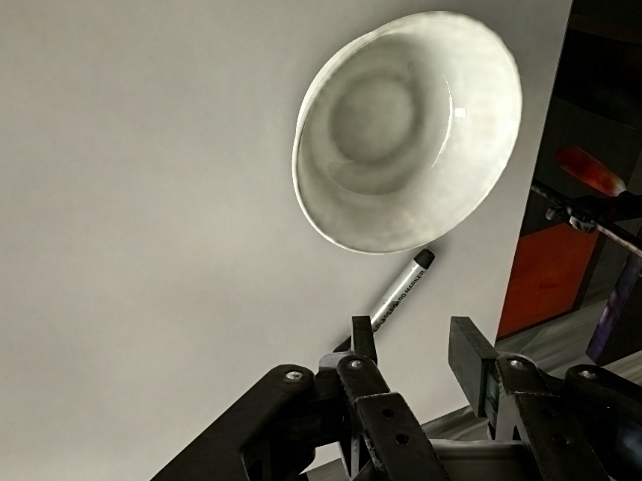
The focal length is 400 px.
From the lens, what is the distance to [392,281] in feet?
1.153

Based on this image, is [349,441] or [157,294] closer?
[349,441]

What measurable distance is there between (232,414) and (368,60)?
188mm

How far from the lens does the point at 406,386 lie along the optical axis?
1.514 ft

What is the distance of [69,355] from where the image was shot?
0.293m

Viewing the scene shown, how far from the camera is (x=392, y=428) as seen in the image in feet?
0.279

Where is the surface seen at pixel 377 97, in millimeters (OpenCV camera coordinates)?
(33, -84, 236)

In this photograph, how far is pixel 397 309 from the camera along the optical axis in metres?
0.376

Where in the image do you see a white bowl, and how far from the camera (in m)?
[434, 146], 0.255 m

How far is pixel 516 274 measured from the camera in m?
1.650

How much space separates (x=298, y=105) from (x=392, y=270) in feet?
0.542

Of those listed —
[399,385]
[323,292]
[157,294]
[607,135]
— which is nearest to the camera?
[157,294]

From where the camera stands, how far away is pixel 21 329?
0.270 metres

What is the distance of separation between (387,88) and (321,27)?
49mm

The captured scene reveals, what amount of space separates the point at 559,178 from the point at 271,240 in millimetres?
1438

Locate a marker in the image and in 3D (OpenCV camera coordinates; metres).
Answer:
[397,290], at (0.065, 0.043, 0.339)

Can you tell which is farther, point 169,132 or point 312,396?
point 169,132

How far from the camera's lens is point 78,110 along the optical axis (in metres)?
0.208

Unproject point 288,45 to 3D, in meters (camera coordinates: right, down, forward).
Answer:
(-0.017, -0.105, 0.219)
